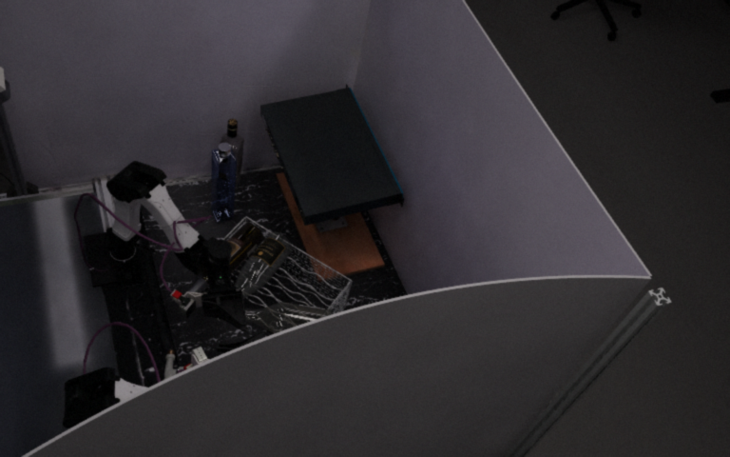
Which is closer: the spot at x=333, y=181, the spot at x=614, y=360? The spot at x=614, y=360
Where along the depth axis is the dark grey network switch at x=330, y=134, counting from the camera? Approximately 2.2 meters
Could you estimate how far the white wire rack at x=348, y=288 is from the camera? Approximately 2.1 meters
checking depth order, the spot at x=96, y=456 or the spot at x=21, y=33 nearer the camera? The spot at x=96, y=456
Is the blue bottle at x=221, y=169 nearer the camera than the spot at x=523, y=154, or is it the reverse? The spot at x=523, y=154
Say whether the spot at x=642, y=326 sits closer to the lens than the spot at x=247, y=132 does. Yes
